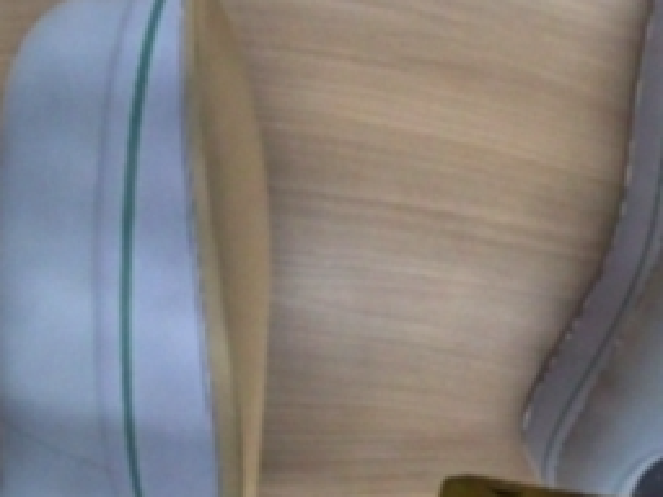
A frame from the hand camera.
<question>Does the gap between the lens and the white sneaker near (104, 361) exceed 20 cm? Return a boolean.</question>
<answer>False</answer>
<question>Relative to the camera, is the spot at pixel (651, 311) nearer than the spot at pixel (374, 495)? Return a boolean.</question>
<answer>True</answer>
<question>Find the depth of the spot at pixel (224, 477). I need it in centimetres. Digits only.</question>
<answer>12.0</answer>
